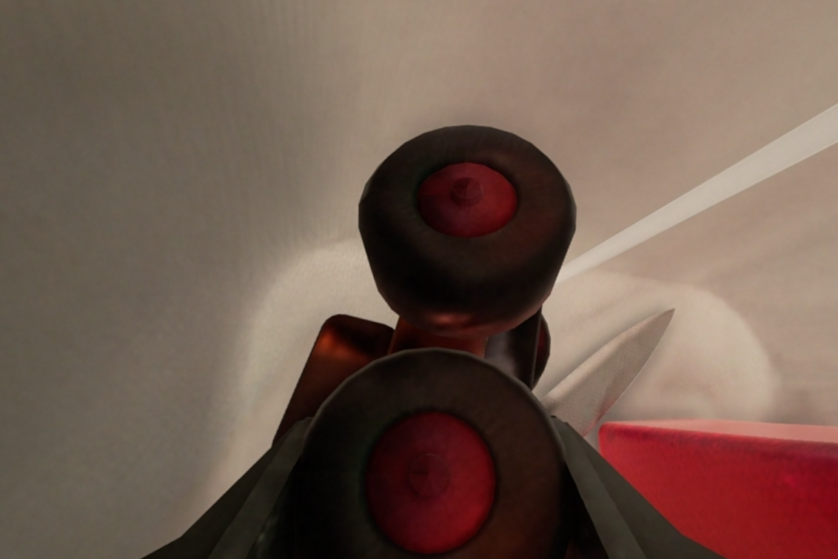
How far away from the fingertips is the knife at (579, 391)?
11.6 cm
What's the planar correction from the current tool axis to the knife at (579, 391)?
right: 5.9 cm and down: 4.9 cm
